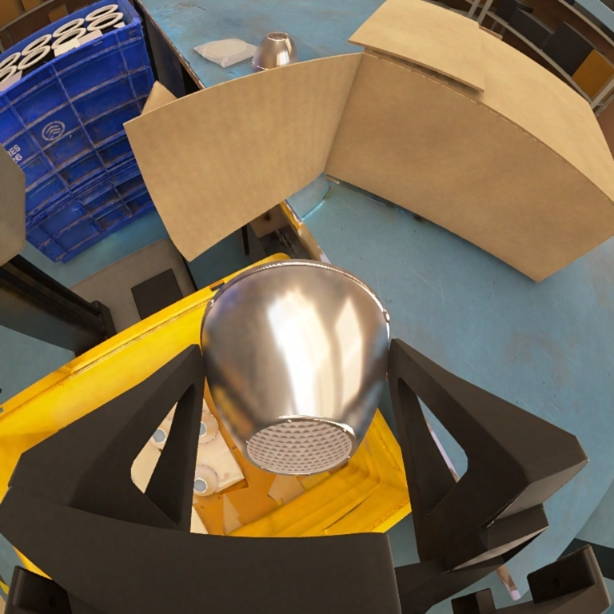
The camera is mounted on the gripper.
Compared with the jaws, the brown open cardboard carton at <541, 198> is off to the right.
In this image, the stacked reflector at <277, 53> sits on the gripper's left.
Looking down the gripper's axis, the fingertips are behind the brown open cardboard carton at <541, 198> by 16.9 centimetres.
